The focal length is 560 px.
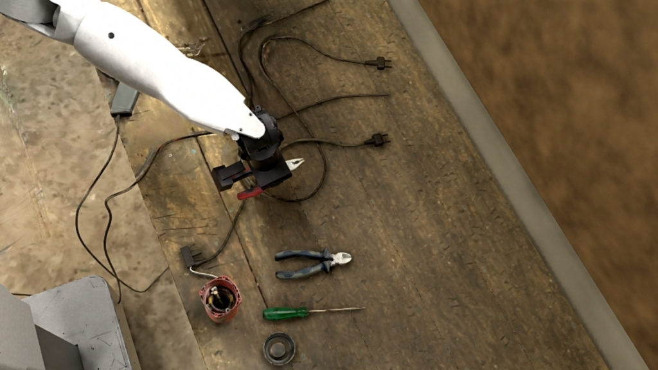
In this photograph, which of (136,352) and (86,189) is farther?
(86,189)

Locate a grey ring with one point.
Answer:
(290,356)

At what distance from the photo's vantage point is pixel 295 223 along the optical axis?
1.214m

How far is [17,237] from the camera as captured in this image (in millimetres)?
1973

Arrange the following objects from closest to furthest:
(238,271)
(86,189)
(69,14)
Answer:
(69,14) < (238,271) < (86,189)

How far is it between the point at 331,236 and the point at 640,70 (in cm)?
65.6

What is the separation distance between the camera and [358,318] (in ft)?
3.777

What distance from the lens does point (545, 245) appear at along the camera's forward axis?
1262 mm

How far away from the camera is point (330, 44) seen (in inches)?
55.89

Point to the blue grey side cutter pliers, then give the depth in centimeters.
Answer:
(289,275), 114.8 centimeters

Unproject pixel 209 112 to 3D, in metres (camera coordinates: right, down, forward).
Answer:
(-0.194, -0.117, 0.908)

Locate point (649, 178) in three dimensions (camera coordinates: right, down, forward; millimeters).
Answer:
(523, -10, 914)

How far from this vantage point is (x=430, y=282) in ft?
3.951

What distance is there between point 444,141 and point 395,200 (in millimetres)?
206

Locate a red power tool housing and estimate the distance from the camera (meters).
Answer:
(222, 317), 1.009 meters

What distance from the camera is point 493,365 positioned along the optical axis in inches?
45.35

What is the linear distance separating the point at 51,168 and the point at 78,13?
4.557 ft

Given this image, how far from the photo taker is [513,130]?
1.195m

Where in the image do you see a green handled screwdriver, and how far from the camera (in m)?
(292,313), 1.115 m

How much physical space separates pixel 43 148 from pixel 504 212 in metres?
1.708

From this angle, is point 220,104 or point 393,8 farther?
point 393,8
